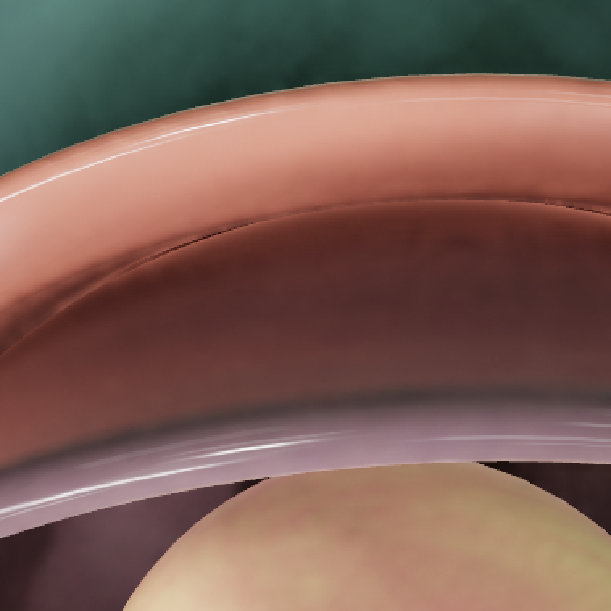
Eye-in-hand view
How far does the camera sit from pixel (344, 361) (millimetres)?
60 millimetres
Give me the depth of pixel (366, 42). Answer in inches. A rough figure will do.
5 inches
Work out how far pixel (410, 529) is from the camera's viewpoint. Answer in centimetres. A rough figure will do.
10 centimetres
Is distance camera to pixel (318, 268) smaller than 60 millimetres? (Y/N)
N
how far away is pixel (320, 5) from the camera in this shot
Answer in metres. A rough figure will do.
0.12 metres
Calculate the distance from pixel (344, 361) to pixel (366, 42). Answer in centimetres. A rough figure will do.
7 centimetres
